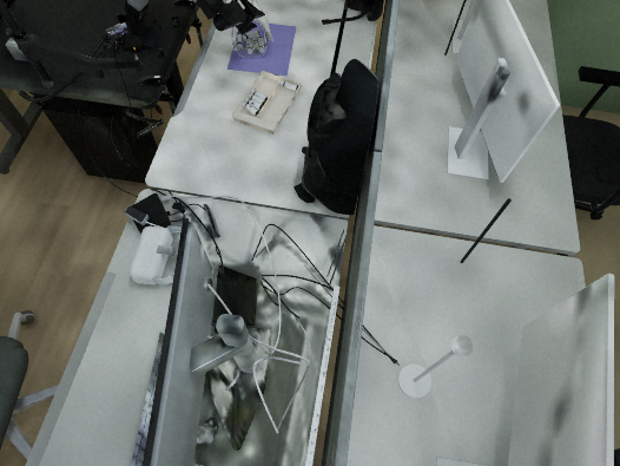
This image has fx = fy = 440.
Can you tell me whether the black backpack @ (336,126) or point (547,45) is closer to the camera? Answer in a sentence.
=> Of point (547,45) and the black backpack @ (336,126), the one nearer the lens is the black backpack @ (336,126).
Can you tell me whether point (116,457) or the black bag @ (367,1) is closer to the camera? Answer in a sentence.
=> Of the black bag @ (367,1) and point (116,457), the one nearer the lens is point (116,457).
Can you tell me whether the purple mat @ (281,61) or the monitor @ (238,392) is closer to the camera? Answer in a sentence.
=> Of the monitor @ (238,392) and the purple mat @ (281,61), the one nearer the lens is the monitor.
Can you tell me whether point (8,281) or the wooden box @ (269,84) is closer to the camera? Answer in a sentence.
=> Of the wooden box @ (269,84) and point (8,281), the one nearer the lens is the wooden box @ (269,84).
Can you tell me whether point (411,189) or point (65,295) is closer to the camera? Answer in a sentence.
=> Of point (65,295) and point (411,189), the one nearer the lens is point (411,189).
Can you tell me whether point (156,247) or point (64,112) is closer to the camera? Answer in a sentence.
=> Of point (64,112) and point (156,247), the one nearer the lens is point (156,247).
